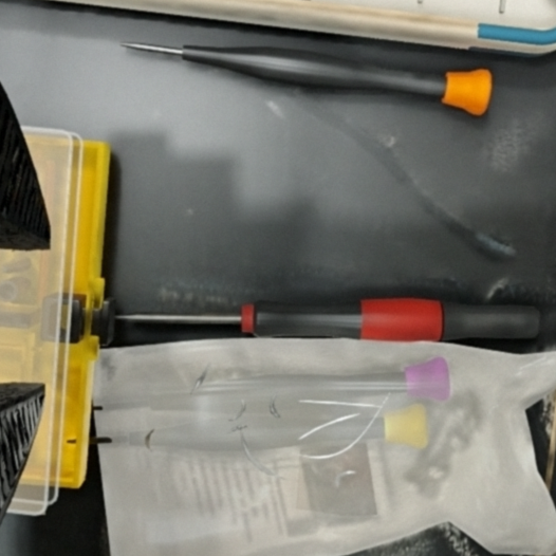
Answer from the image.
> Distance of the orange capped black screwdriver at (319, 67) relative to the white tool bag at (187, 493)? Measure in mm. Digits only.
144
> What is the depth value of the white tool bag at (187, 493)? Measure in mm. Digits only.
282
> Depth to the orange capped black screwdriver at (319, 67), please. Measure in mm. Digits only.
265
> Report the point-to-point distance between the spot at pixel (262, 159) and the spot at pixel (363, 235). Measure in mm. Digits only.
42
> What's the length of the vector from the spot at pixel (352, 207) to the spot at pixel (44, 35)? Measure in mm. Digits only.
114
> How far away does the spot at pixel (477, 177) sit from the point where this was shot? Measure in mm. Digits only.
279
